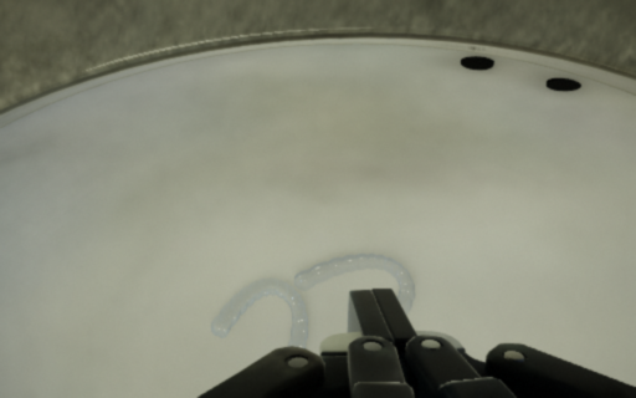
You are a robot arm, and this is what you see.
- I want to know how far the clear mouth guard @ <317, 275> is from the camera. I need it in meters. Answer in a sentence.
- Relative to the camera, the clear mouth guard @ <317, 275> sits at a depth of 0.277 m.
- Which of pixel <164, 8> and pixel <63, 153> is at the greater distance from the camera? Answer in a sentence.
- As for pixel <164, 8> and pixel <63, 153>, the farther away is pixel <63, 153>.
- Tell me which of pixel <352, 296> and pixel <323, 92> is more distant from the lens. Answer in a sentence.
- Of pixel <352, 296> and pixel <323, 92>, the camera is farther from pixel <323, 92>.
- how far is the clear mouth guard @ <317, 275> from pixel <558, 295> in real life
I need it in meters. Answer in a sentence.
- The distance from pixel <558, 295> to the clear mouth guard @ <317, 275> is 0.131 m.
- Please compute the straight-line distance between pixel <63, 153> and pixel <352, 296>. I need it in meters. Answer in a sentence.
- A straight line from pixel <63, 153> to pixel <352, 296> would be 0.115 m long.
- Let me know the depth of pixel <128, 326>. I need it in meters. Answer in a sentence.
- Seen from the camera, pixel <128, 326> lies at a depth of 0.272 m.
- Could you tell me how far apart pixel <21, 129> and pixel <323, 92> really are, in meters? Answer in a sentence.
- Taking depth into account, pixel <21, 129> and pixel <323, 92> are 0.103 m apart.
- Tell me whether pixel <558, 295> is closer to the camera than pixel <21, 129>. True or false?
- False
